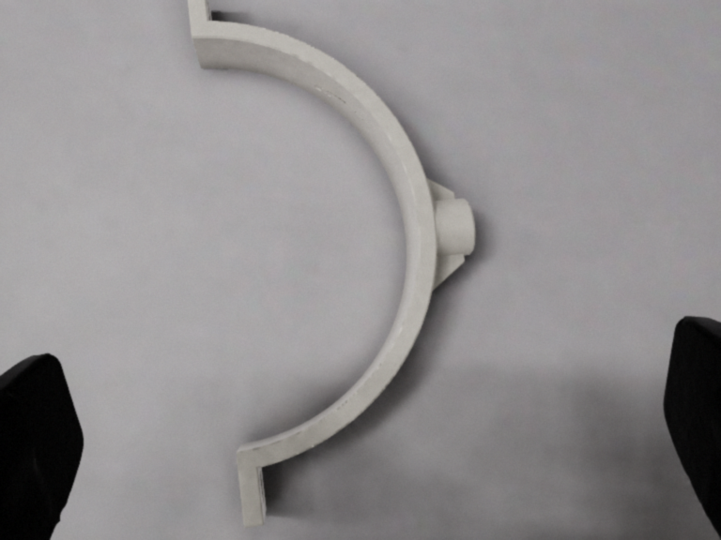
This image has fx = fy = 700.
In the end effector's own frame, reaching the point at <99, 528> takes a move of 7.2 centimetres left, 7.6 centimetres down and 3.4 centimetres forward.
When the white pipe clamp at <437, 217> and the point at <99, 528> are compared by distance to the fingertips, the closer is the white pipe clamp.
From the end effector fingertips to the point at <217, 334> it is 8.8 centimetres.
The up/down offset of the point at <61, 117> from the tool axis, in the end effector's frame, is 1.7 centimetres up.
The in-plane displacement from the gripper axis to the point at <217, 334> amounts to 4.3 centimetres left and 3.6 centimetres down.
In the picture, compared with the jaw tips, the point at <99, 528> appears lower.
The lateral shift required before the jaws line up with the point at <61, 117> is 8.8 centimetres left.
